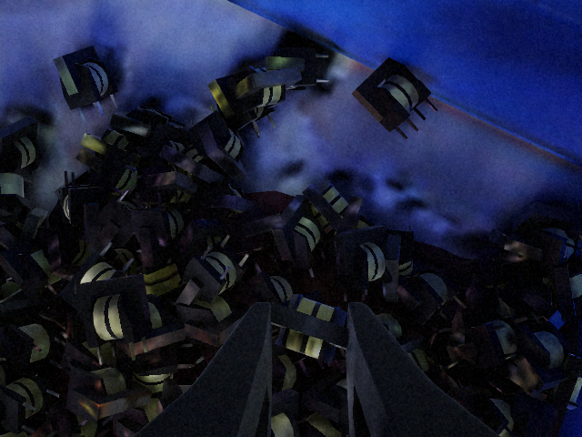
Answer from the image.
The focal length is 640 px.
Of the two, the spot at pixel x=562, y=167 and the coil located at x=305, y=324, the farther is the spot at pixel x=562, y=167.
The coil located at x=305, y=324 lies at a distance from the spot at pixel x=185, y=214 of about 7 centimeters.
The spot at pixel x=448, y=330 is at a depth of 17 centimeters.
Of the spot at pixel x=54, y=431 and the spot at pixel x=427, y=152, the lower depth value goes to the spot at pixel x=54, y=431.
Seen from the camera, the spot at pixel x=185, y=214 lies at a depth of 17 centimeters.
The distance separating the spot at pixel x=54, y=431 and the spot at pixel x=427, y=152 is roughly 12 centimeters.
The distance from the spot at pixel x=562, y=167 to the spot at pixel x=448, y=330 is 6 centimeters.
